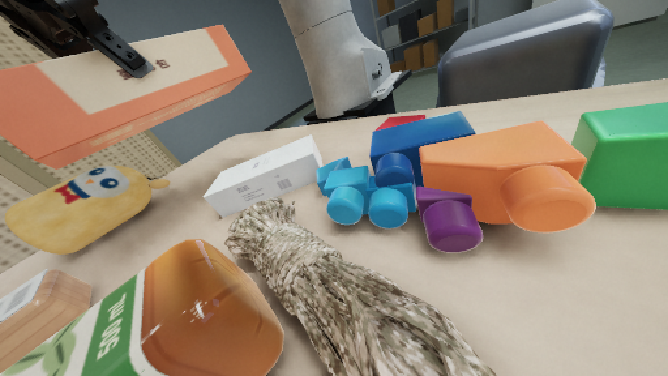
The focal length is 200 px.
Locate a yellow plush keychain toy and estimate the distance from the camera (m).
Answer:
[93, 196], 0.305 m

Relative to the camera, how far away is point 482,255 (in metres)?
0.102

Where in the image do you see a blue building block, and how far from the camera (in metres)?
(402, 167), 0.122 metres

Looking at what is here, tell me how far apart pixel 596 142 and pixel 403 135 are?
90 mm

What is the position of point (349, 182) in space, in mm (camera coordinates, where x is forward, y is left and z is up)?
(140, -11, 4)

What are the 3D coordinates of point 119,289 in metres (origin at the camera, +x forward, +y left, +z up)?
(0.086, 0.094, -0.044)

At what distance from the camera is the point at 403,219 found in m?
0.125

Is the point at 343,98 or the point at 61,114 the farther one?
the point at 343,98

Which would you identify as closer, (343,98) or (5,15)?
(5,15)

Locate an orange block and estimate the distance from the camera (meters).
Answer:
(516, 172), 0.089 meters

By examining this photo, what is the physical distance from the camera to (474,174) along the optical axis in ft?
0.327

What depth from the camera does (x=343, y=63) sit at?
337 millimetres

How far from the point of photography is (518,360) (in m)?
0.071

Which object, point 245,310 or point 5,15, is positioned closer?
point 245,310

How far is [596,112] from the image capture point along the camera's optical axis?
0.313ft

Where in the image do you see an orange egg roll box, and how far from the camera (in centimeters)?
(183, 78), 21.7 centimeters

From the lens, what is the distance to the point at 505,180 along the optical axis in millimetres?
92

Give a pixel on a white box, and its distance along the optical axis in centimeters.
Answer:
(294, 174), 21.2 centimeters

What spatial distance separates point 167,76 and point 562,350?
1.112ft

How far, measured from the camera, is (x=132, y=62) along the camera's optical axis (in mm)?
183

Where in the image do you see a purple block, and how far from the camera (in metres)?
(459, 223), 0.094 metres

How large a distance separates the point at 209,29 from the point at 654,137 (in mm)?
359
